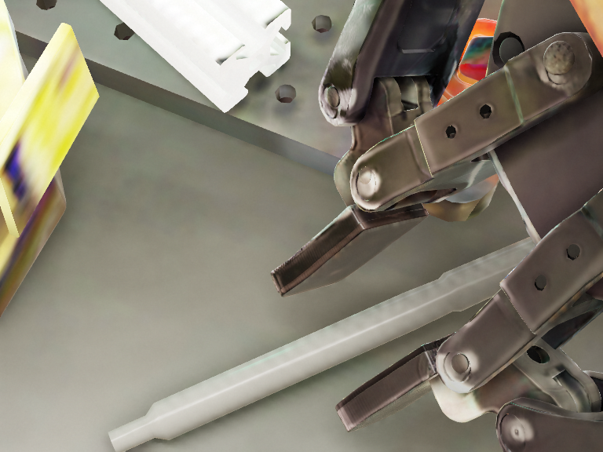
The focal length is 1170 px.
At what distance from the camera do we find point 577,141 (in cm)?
21.8

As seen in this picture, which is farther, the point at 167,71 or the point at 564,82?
the point at 167,71

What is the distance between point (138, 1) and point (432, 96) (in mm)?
89

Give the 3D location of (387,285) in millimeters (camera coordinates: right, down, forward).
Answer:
(23, 16, 315)

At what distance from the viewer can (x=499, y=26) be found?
0.226m

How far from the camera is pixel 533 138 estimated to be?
0.739 ft

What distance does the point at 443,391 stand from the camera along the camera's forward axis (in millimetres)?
253

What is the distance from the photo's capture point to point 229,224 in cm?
32.3

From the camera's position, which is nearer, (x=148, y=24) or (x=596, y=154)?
(x=596, y=154)

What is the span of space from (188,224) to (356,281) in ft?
0.162

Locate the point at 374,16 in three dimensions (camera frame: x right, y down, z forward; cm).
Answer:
(1.5, -4.4, 24.3)

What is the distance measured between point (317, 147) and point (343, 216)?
0.183 feet

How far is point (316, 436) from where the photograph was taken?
0.298m

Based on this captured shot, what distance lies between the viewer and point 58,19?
1.093 ft

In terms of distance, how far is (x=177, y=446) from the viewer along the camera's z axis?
29.7 cm

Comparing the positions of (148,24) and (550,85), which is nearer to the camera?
(550,85)

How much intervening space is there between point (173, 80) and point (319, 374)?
9.1 centimetres
